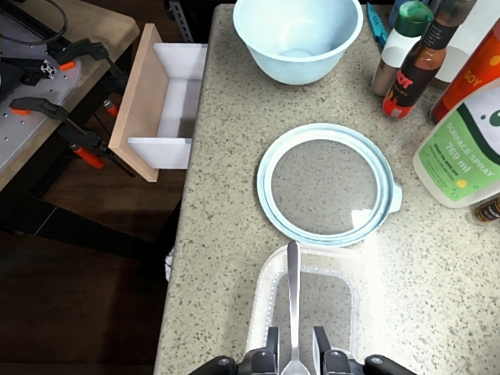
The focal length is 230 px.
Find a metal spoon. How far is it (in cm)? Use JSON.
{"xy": [293, 374], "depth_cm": 25.7}
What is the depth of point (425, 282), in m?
0.296
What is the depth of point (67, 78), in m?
0.467
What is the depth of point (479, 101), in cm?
23.1
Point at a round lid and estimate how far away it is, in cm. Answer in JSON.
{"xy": [304, 195], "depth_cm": 33.0}
